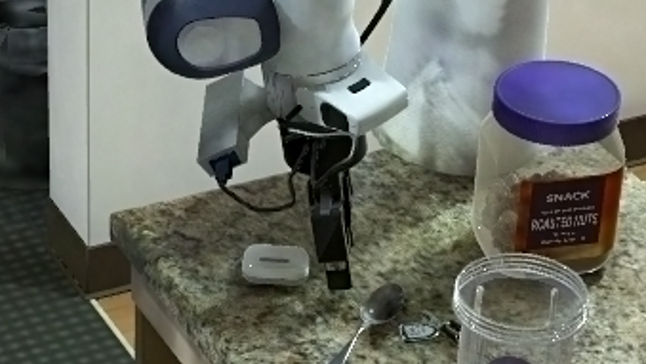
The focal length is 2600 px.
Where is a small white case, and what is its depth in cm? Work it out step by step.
Position in the image: (284, 263)
Edges: (242, 262), (308, 266)
Apparent size = √((308 − 242)² + (266 − 262)²) = 66 px
Real size ≈ 6.0 cm
Distance = focal length × real size / apparent size = 2600 × 6.0 / 66 = 236.4 cm
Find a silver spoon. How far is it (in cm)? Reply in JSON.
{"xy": [382, 298], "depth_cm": 232.8}
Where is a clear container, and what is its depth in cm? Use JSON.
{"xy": [528, 296], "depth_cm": 208.3}
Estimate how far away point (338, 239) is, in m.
2.26
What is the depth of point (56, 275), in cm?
404.7
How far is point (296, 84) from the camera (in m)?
2.21
